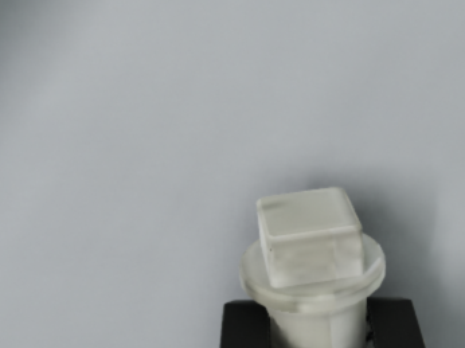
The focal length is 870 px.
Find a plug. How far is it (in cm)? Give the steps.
Pixel: (289, 272)
Edges: (246, 291), (384, 272)
Span in the image = √((384 − 246)² + (291 − 272)²) = 139 px
Real span ≈ 2.5 cm
Depth = focal length × real span ÷ span in the image = 870 × 2.5 ÷ 139 = 15.6 cm
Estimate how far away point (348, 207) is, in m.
0.157
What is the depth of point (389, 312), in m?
0.157
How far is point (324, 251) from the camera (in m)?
0.151
